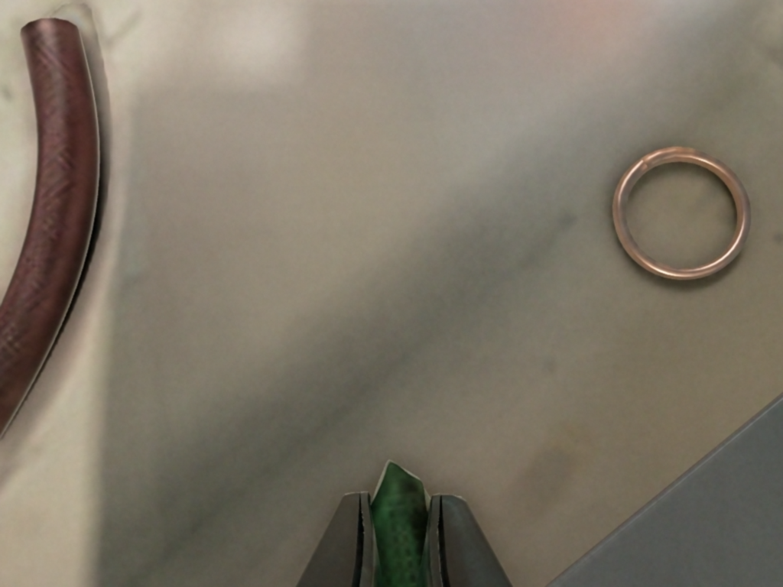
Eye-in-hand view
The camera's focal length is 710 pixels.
> For the fingers to point straight at the copper ring, how much horizontal and vertical travel is needed? Give it in inches. Reply in plain English.
Before approaching the copper ring, the arm must first move 1.5 inches to the right and 1.3 inches up.
> distance left right from fingers to the red handled pliers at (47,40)? Give it in inches. Reply in plain English.
The left-right offset of the red handled pliers with respect to the end effector is 2.1 inches to the left.
> What's the approach distance from the fingertips to the red handled pliers? Give it in inches. Reply in plain English.
The axial distance from the jaws to the red handled pliers is 2.1 inches.
> After going 0.92 inches forward, am I still short of the copper ring?
yes
